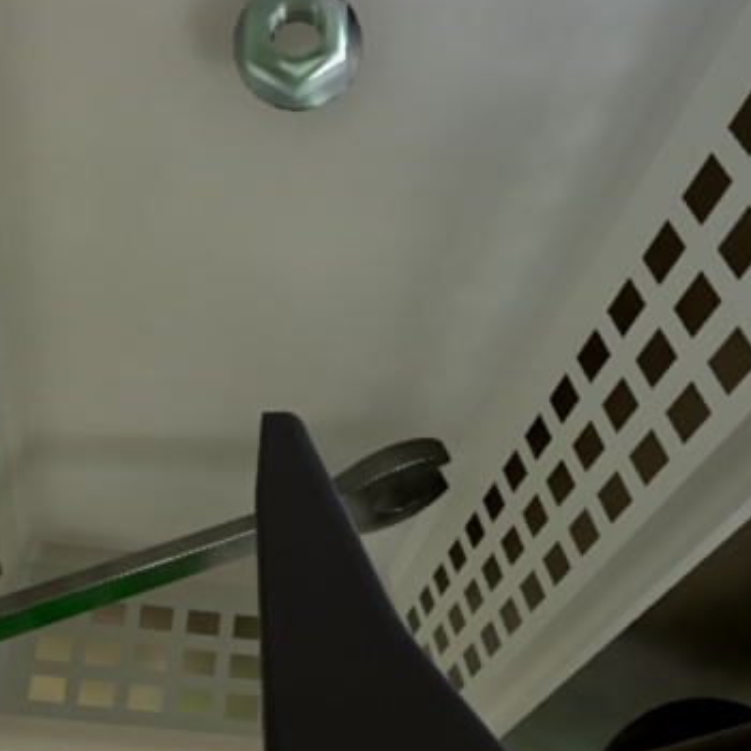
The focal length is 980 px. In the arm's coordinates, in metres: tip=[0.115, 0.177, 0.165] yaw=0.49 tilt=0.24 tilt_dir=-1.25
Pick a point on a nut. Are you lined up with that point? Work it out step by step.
Nut: pixel (252, 39)
Where the gripper would land: (184, 12)
Gap right in the image ≈ 0.010 m
Gap up in the image ≈ 0.004 m
Image right, in the arm's axes = (cos(yaw), sin(yaw)) = (cos(0.49), sin(0.49)) = (0.882, 0.471)
Image up, in the arm's axes = (-sin(yaw), cos(yaw)) = (-0.471, 0.882)
Move = gap right · image right + gap up · image up = 0.010 · (0.882, 0.471) + 0.004 · (-0.471, 0.882) = (0.007, 0.008) m
Goal = tip + move = (0.115, 0.177) + (0.007, 0.008) = (0.122, 0.185) m
Distance to move = √(0.007² + 0.008²) = 0.011 m
Lined up (within 0.02 m)? 0.011 < 0.02, so yes
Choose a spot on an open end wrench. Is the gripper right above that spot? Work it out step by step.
Open end wrench: pixel (95, 593)
Where the gripper would land: (184, 12)
Gap right in the image ≈ -0.021 m
Gap up in the image ≈ -0.100 m
Image right, in the arm's axes = (cos(yaw), sin(yaw)) = (cos(0.49), sin(0.49)) = (0.882, 0.471)
Image up, in the arm's axes = (-sin(yaw), cos(yaw)) = (-0.471, 0.882)
Move = gap right · image right + gap up · image up = -0.021 · (0.882, 0.471) + (-0.100) · (-0.471, 0.882) = (0.029, -0.098) m
Goal = tip + move = (0.115, 0.177) + (0.029, -0.098) = (0.144, 0.079) m
Distance to move = √(0.029² + (-0.098)²) = 0.102 m
Lined up (within 0.02 m)? 0.102 ≥ 0.02, so no
